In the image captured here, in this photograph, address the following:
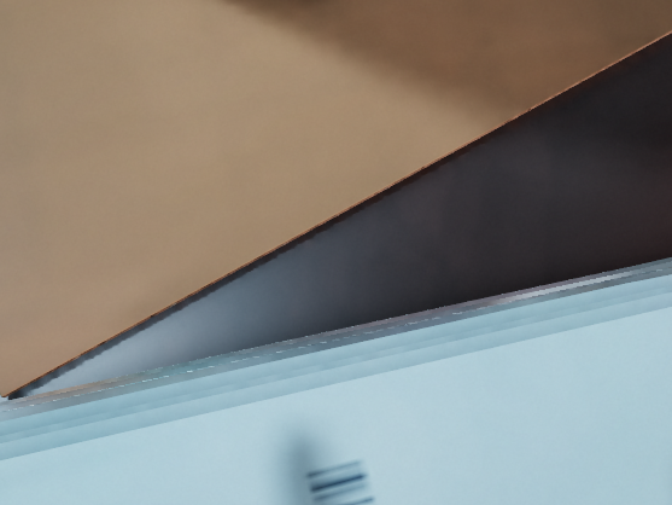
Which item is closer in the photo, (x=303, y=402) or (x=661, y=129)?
(x=303, y=402)

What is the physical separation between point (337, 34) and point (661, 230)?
10.9 centimetres

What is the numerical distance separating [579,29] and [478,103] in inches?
1.60

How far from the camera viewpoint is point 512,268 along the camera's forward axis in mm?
234

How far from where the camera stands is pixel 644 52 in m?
0.255

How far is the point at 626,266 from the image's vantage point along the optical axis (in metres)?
0.239

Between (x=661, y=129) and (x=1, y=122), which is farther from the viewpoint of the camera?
(x=661, y=129)

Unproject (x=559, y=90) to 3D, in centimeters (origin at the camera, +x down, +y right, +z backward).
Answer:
(-4.7, 6.5, -24.4)

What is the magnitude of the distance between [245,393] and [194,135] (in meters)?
0.071

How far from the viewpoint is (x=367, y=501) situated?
0.197m

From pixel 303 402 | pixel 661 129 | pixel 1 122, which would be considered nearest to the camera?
pixel 303 402

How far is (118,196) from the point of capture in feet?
0.724

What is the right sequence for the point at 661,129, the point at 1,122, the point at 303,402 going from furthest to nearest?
the point at 661,129 → the point at 1,122 → the point at 303,402

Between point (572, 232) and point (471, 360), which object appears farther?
point (572, 232)

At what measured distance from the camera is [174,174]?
0.224 m

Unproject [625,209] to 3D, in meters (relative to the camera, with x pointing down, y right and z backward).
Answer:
(-0.012, 0.083, -0.243)

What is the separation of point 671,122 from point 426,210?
81mm

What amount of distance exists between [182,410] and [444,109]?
11.0 cm

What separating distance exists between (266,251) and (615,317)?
93mm

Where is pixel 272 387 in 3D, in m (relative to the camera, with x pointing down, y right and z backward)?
(0.032, -0.015, -0.204)

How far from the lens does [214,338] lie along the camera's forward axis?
22.0cm

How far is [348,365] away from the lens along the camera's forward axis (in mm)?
208

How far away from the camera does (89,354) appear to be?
0.705 feet
